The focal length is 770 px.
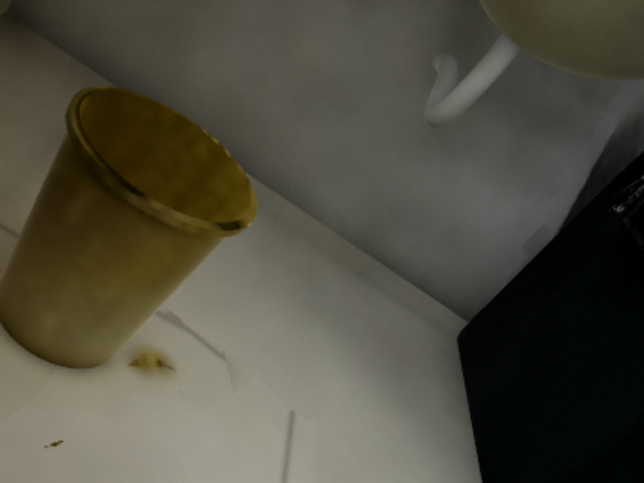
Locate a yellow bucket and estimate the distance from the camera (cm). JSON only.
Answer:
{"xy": [95, 198], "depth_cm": 82.4}

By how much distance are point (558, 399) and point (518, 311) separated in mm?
304

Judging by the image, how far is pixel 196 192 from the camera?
1031 millimetres

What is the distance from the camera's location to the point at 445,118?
4.435ft

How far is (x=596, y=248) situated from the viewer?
1500 millimetres

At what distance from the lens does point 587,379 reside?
1.300 meters

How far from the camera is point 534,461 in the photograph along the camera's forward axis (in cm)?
129.5

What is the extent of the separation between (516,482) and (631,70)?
0.685m

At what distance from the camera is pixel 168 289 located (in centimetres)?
92.6

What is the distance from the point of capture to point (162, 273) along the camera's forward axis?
888mm

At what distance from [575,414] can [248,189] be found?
68.6cm

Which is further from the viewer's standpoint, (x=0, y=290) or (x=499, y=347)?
(x=499, y=347)

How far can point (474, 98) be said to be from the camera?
131.7cm

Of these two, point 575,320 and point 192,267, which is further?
point 575,320

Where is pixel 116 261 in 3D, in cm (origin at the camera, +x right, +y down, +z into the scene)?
(-23.0, 2.3, 85.8)

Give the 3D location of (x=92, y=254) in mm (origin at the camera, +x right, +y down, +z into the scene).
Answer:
(-256, 14, 855)

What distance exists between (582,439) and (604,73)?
0.568 metres

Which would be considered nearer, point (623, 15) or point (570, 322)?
point (623, 15)
